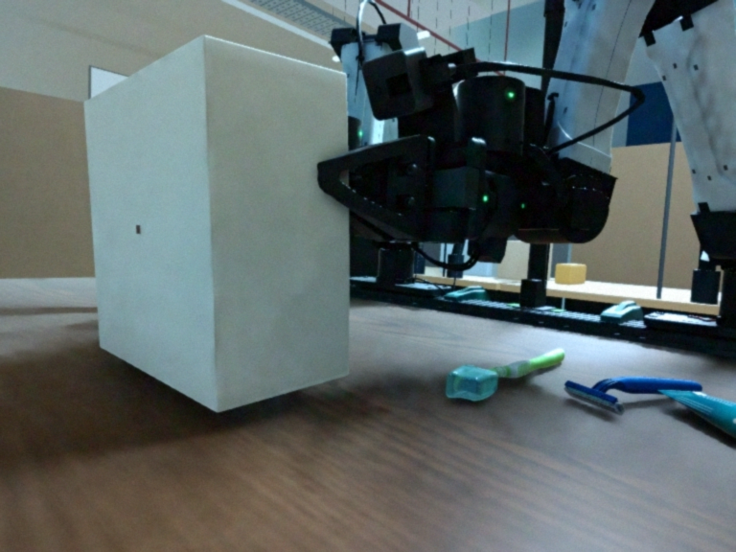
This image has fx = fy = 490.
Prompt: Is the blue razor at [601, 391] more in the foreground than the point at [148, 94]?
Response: no

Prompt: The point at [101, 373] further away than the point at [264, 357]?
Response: yes

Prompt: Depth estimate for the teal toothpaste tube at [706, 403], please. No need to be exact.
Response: 30 cm

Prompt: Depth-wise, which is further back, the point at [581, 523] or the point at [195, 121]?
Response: the point at [195, 121]

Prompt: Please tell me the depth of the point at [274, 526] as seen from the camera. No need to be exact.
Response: 18 cm

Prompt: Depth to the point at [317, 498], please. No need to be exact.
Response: 20 cm

